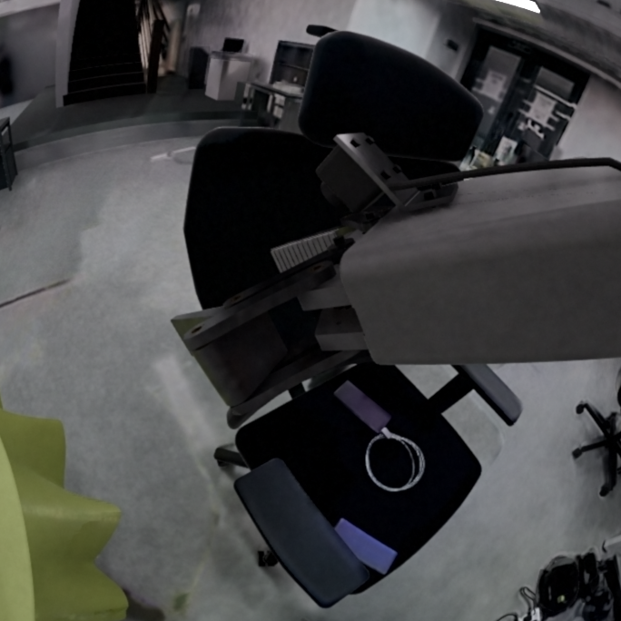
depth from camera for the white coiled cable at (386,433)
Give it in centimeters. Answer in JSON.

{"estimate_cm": 70.3}

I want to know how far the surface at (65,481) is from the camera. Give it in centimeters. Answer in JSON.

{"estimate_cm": 76.0}

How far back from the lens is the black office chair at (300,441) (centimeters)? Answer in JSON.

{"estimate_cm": 66.3}

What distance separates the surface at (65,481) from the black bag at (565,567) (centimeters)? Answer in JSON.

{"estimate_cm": 209.0}

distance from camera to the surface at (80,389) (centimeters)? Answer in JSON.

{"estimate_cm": 101.7}

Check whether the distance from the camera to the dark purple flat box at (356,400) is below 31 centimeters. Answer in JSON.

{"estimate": false}

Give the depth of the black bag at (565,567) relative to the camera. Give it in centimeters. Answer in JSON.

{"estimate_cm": 72.7}

